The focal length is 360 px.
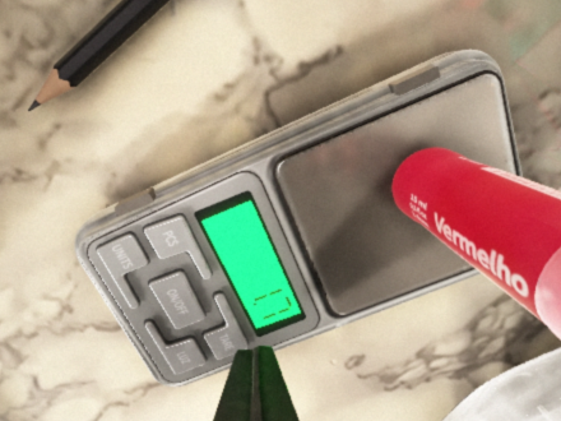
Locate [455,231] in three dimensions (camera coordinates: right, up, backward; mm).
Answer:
(31, -4, -70)

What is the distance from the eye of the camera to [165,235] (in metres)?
0.090

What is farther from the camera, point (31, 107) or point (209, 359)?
point (209, 359)

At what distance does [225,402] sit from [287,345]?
0.040m

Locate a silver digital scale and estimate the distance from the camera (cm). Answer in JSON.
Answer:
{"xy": [282, 273], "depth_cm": 10.1}

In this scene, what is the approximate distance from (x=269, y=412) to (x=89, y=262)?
0.192 ft

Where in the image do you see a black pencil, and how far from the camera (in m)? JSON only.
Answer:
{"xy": [79, 58], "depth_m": 0.081}

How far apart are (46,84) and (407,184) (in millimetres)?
91

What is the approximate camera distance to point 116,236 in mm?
90

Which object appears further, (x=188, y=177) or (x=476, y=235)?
(x=188, y=177)

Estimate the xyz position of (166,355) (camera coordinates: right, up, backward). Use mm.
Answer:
(-34, -42, -104)

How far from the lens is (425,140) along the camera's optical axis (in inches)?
3.64

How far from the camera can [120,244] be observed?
9.0 cm

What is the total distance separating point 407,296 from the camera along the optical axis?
0.362ft

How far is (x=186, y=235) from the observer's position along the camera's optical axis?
9.1 centimetres

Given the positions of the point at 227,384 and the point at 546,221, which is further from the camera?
the point at 227,384

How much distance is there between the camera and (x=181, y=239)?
0.300 ft

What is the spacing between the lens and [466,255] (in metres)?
0.070

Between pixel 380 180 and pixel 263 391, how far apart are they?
0.056 m
